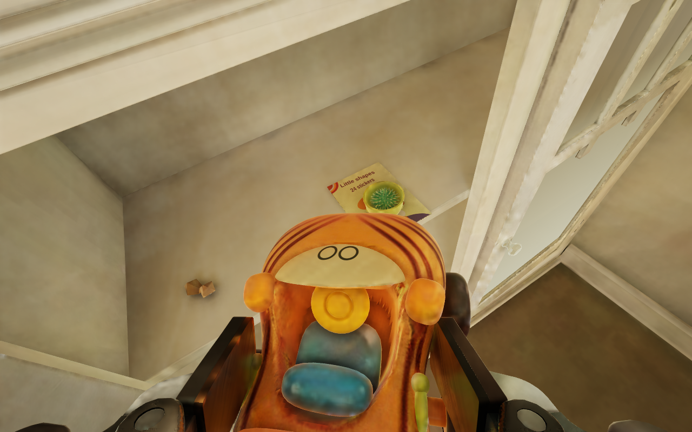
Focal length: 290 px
From the lens, the spiky ball located at (381, 197) is about 42 cm away.
In this image, the depth of pixel (356, 115) is roughly 62 cm.
The depth of pixel (288, 175) exceeds that of pixel (421, 412) by 44 cm.
The depth of pixel (565, 272) is 103 cm.
